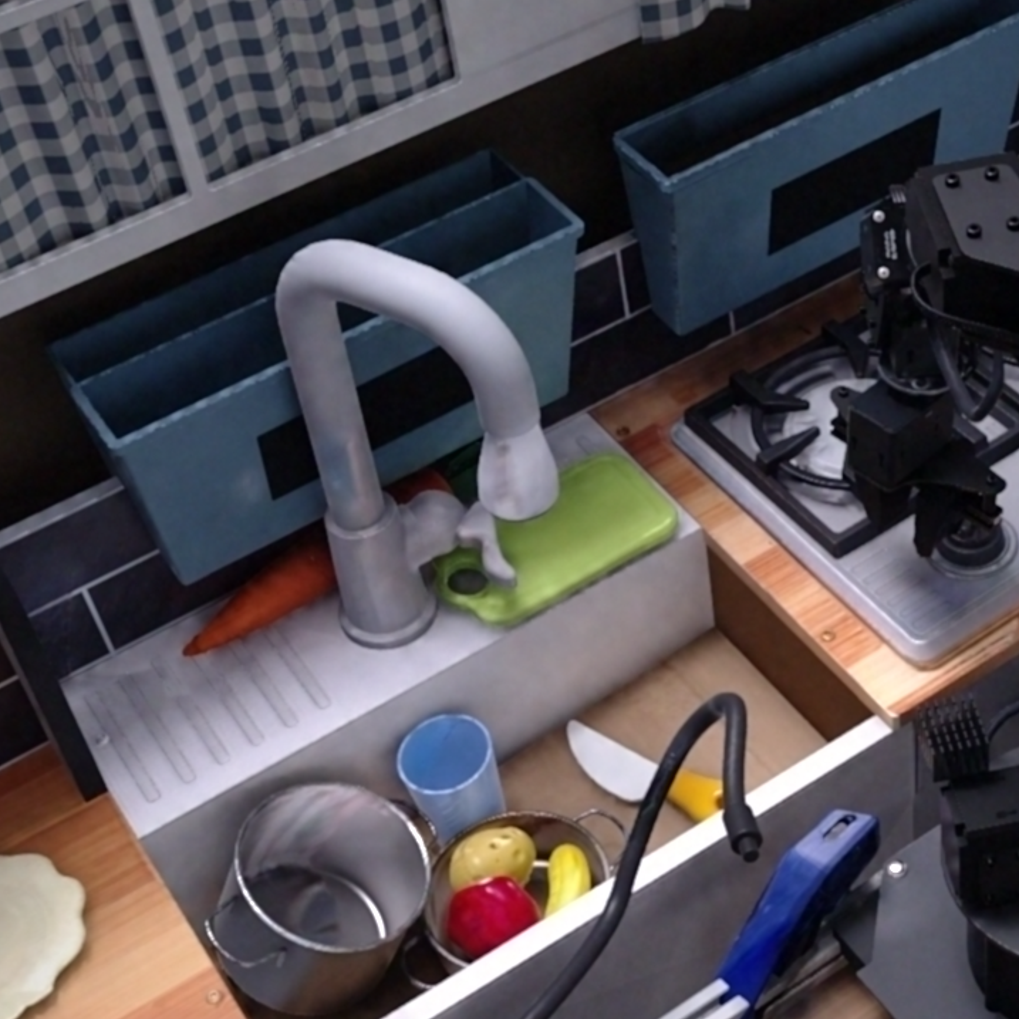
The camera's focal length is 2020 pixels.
> If I'm looking through this camera, how far away is the tall metal pot at [290, 944]? [centimeters]
The camera is 91.6 centimetres from the tall metal pot at [290, 944].
> For the log: distance between the knife at [601, 756] and the tap lever at [441, 536]? [centimeters]
I'd say 15.2 centimetres.
> For a 10 centimetres opening, is the tall metal pot at [290, 944] narrow enough?
Yes
> What's the length of the vector from the tap spout at [377, 273] to the tall metal pot at [290, 944]? [centimeters]
Close to 31.1 centimetres.
